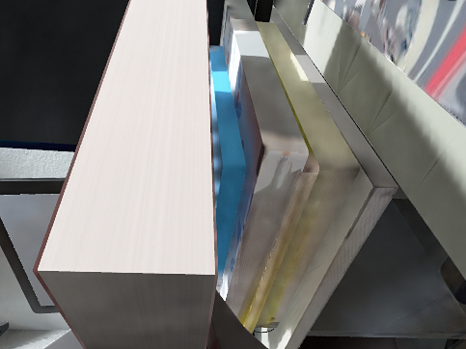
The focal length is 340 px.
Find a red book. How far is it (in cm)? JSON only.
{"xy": [97, 255], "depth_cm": 4.3}
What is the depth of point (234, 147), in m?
0.227
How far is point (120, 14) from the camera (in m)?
0.286
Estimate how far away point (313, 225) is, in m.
0.228
